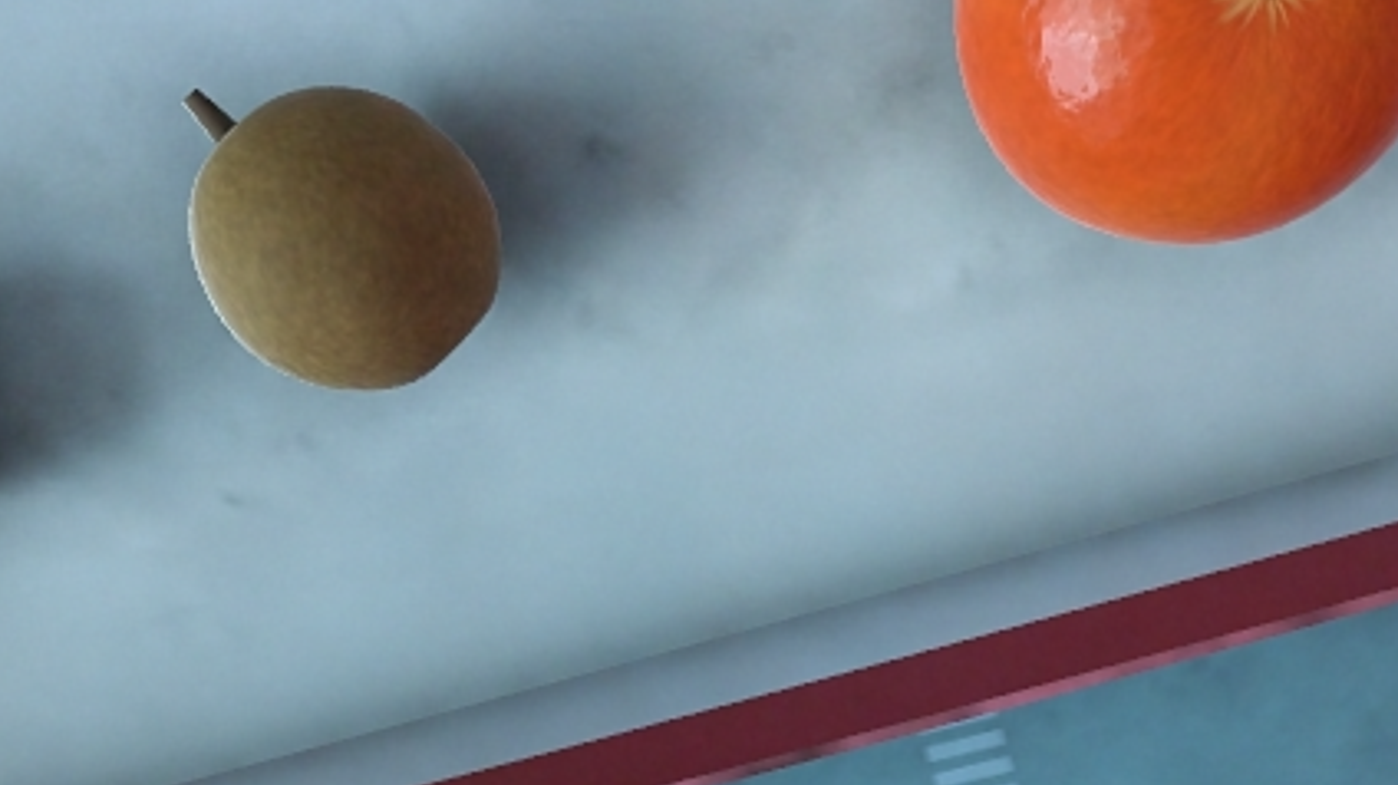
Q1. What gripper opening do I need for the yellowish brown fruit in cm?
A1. 2.7 centimeters

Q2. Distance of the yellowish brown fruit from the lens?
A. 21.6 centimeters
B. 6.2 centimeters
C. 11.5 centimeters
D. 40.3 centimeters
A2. C. 11.5 centimeters

